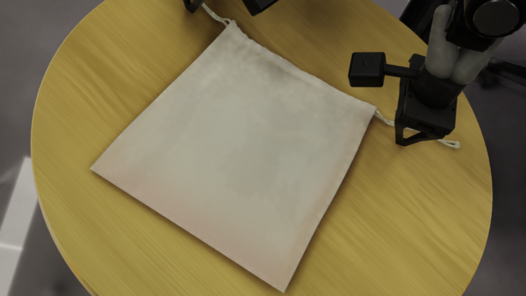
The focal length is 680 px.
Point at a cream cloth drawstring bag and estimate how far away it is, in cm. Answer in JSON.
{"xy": [265, 121], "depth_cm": 88.6}
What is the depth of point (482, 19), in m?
0.714
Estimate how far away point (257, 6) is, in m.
0.855
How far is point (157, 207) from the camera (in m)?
0.796
